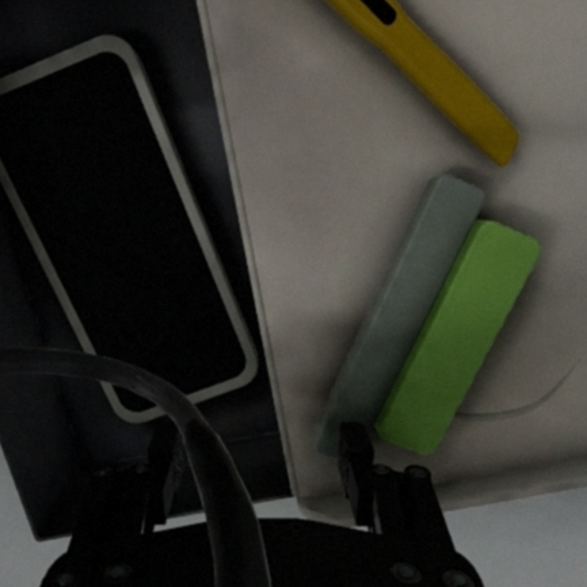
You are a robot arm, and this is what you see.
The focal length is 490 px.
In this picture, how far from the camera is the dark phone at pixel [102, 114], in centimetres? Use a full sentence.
The dark phone at pixel [102, 114] is at a depth of 21 centimetres.
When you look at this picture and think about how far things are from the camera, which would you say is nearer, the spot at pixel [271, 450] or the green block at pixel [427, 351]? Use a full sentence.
Of the green block at pixel [427, 351] and the spot at pixel [271, 450], the one nearer the lens is the green block at pixel [427, 351].
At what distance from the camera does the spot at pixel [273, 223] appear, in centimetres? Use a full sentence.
The depth of the spot at pixel [273, 223] is 17 centimetres.
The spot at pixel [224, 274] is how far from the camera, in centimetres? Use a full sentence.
The spot at pixel [224, 274] has a depth from the camera of 23 centimetres.
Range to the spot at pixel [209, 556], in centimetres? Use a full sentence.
The range from the camera to the spot at pixel [209, 556] is 10 centimetres.
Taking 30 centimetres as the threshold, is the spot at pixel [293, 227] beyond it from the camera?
no
